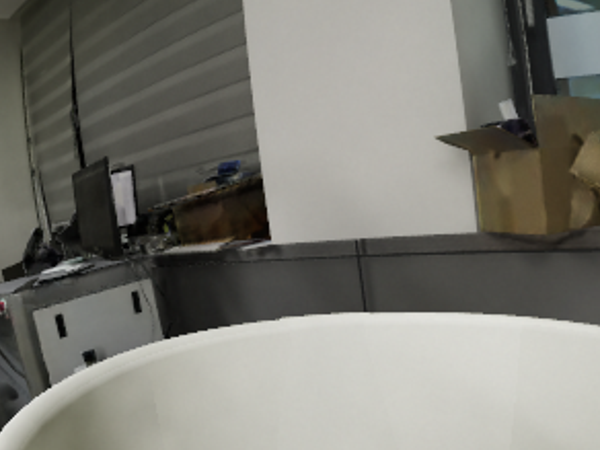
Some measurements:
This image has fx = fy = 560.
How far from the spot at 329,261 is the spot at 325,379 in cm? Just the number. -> 169.9
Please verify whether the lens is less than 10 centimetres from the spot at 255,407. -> yes
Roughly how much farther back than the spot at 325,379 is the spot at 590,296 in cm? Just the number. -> 116.7
